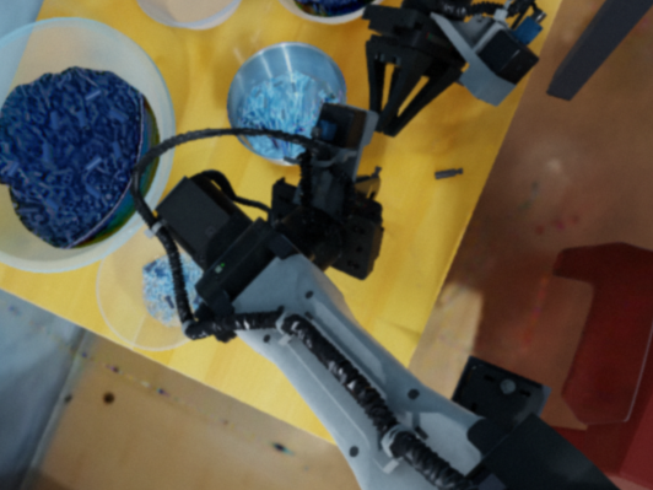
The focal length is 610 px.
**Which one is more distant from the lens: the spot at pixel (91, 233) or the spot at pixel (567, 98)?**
the spot at pixel (567, 98)

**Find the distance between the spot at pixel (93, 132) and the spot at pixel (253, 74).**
19.1 centimetres

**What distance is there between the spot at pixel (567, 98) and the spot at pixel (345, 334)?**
100.2 centimetres

